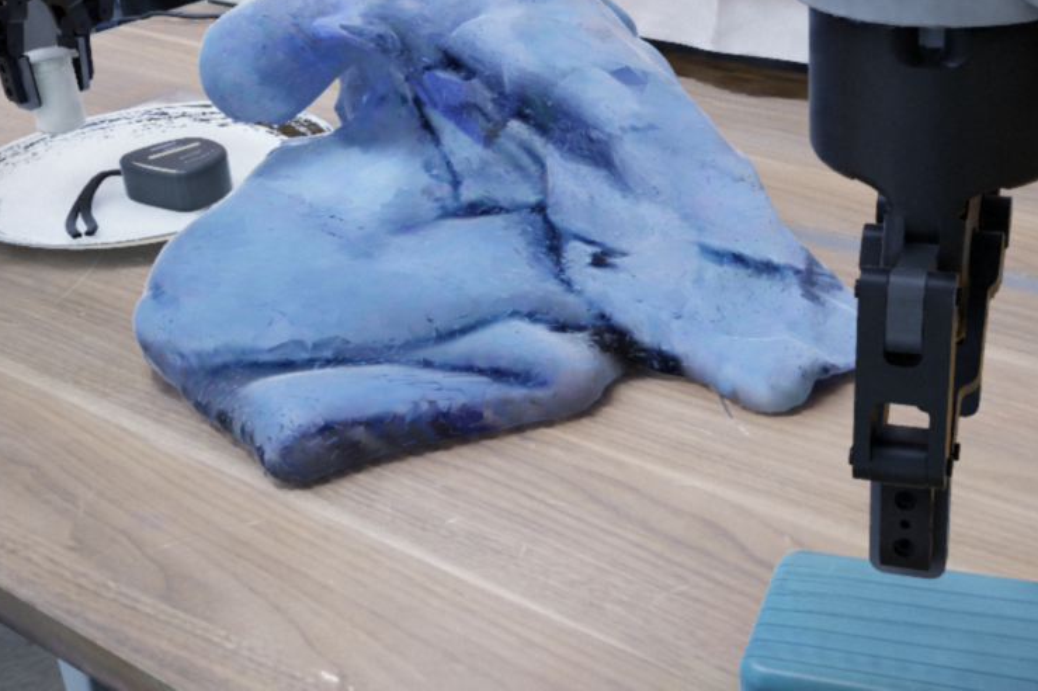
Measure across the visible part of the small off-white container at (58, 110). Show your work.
Real span ≈ 4.3 cm
Endpoints: (48, 71), (64, 133)
Apparent span = √((64 - 48)² + (133 - 71)²) = 64 px
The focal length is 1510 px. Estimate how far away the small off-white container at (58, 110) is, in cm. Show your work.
Distance = focal length · real span / apparent span = 1510 · 4.3 / 64 = 101.5 cm
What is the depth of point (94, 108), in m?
1.20
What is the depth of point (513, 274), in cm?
77.2
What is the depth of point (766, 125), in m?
1.08
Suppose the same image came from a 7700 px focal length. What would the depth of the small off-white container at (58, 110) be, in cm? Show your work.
Distance = focal length · real span / apparent span = 7700 · 4.3 / 64 = 517.3 cm
